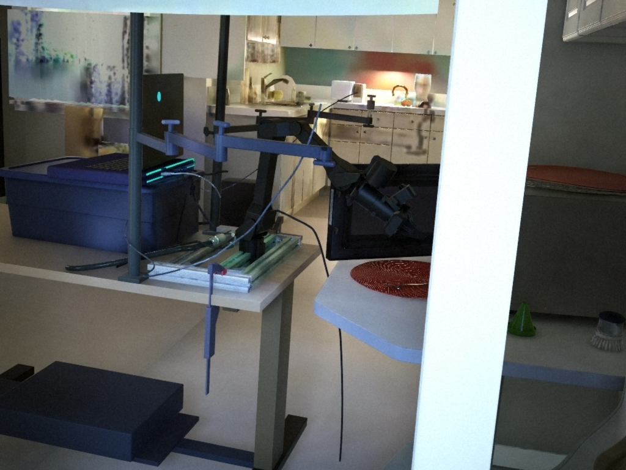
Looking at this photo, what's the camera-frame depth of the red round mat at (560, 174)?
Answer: 2.03 m.
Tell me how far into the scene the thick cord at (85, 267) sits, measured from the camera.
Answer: 1.88 m.
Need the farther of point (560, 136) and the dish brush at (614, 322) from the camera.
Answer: Point (560, 136).
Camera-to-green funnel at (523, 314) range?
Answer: 1.67 m.
